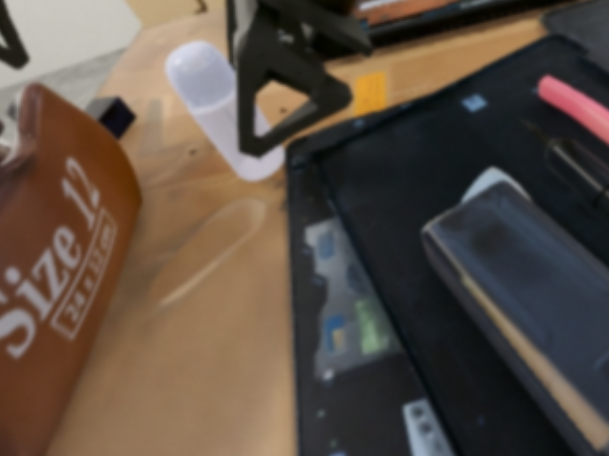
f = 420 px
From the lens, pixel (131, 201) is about 14.4 in away.
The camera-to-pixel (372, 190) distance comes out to 10.1 in.
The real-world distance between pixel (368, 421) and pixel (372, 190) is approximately 5.2 in.
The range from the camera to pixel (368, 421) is 7.3 in.
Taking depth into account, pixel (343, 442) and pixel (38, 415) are 6.6 in apart.
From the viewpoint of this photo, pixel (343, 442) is 7.3 in away.
